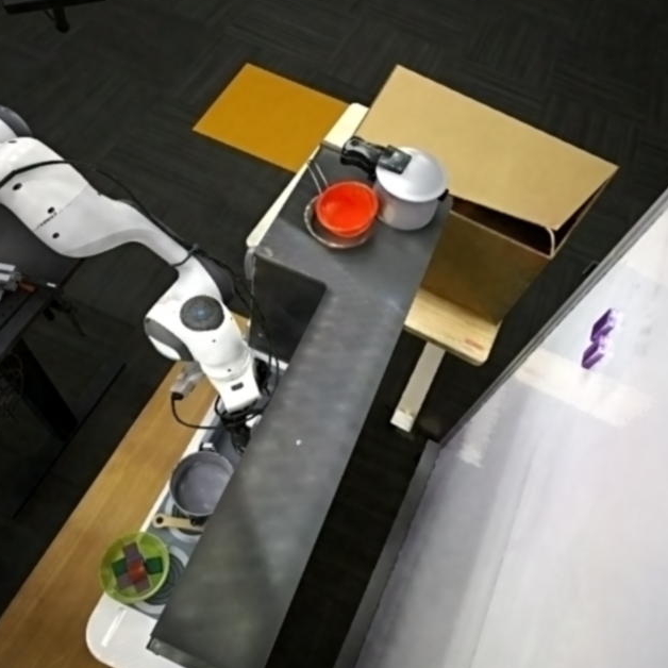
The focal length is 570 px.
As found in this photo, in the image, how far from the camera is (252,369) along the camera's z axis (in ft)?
3.30

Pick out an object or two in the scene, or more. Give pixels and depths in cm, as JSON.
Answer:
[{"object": "large grey pot", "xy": [397, 210], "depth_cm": 102.4}, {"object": "orange red bowl", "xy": [343, 202], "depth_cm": 105.6}]

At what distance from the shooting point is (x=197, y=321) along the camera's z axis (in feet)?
2.95

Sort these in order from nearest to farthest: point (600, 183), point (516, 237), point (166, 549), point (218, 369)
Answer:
point (218, 369), point (166, 549), point (516, 237), point (600, 183)

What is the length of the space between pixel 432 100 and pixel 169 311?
105.2cm

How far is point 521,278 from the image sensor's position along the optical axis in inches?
57.89

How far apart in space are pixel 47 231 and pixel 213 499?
1.945 feet

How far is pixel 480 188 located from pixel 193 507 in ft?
3.34

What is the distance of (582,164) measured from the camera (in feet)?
5.14

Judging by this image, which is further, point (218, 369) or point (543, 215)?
point (543, 215)

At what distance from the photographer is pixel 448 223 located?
4.716 feet

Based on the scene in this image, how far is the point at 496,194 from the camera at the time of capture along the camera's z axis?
1459 mm

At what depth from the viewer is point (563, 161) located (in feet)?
5.12

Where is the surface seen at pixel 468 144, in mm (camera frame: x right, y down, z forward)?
(360, -509, 1535)

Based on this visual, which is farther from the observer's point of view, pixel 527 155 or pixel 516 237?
pixel 527 155

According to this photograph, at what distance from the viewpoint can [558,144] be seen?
62.76 inches

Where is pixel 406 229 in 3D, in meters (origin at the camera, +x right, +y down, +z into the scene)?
(0.135, -0.194, 1.060)

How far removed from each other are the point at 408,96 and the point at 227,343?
102.3 cm
